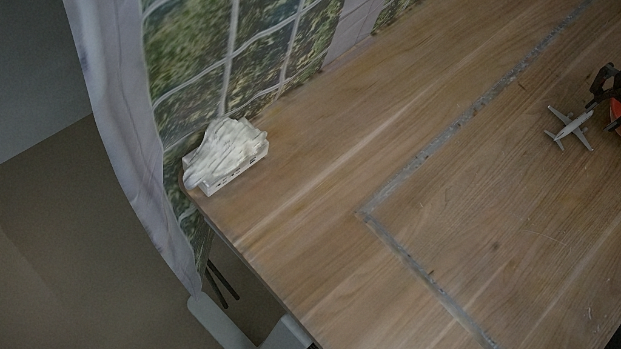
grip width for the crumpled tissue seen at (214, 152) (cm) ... 7
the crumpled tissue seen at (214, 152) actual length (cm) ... 14
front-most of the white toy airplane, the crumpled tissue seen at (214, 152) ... crumpled tissue
